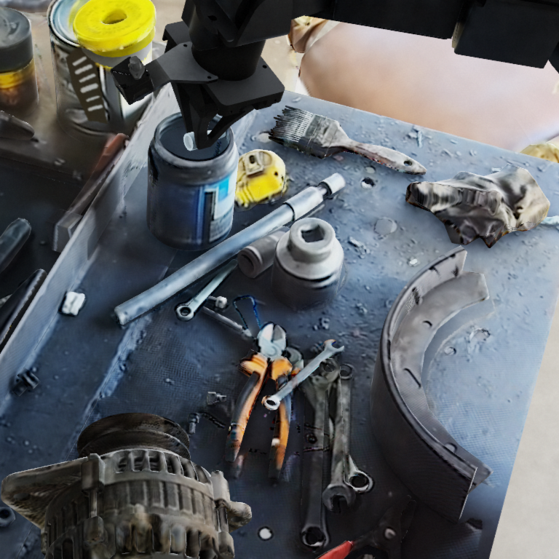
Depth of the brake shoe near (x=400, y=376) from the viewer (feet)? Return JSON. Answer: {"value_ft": 3.9}
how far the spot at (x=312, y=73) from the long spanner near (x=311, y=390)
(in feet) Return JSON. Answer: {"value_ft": 2.9}
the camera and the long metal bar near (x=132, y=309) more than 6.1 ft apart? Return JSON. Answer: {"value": false}
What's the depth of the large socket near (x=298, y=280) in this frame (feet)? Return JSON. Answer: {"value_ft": 4.2}
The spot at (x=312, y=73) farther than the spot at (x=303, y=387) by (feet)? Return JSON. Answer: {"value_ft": 2.6}
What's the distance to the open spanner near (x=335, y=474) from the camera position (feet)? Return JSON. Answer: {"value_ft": 3.8}
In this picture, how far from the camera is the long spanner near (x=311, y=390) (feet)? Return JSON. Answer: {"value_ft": 4.0}
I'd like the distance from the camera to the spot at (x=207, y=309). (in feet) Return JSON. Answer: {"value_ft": 4.2}
